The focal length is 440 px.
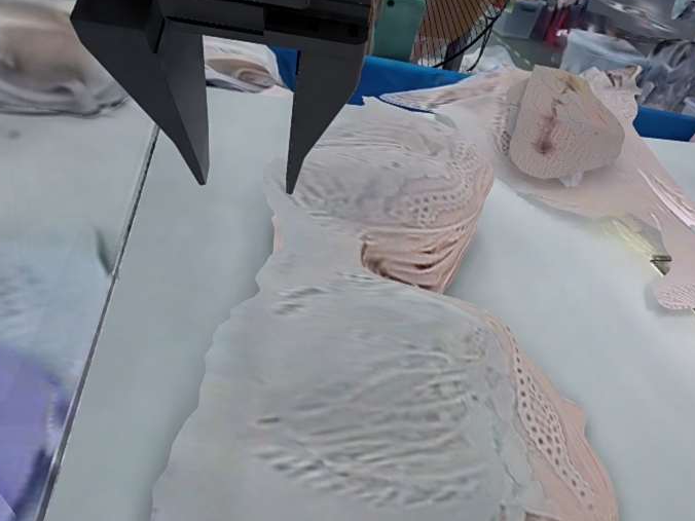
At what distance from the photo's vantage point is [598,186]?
393 millimetres

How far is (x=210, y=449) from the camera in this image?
15.2 cm

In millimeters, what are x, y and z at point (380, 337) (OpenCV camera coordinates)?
(14, 31, 170)

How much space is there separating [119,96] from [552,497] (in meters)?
0.43

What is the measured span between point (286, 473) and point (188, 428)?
0.04 m

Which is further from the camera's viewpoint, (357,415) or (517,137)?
(517,137)

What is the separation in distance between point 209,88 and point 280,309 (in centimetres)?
33.1

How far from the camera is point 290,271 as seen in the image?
21.6 centimetres

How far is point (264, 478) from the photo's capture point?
0.14 meters

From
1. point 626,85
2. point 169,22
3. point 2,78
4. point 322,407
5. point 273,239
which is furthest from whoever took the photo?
point 626,85

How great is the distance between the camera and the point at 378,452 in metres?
0.15

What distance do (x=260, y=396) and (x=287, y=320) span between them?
0.117 feet

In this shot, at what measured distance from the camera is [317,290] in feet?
0.66

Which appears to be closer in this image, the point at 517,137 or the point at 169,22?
the point at 169,22

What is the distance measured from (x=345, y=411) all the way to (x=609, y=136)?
0.40 m

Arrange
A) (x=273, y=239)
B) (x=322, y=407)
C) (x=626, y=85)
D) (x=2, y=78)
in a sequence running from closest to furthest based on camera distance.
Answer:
(x=322, y=407)
(x=273, y=239)
(x=2, y=78)
(x=626, y=85)

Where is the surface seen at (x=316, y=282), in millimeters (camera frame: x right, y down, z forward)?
(-14, 11, 208)

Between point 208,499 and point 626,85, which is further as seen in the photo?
point 626,85

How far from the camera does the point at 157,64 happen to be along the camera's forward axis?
14.9 centimetres

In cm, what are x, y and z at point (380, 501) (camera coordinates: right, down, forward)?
(1.1, 8.1, 14.0)

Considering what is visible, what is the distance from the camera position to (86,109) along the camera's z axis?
14.80 inches

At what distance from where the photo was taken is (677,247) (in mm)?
335

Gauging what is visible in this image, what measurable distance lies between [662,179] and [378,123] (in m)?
0.31
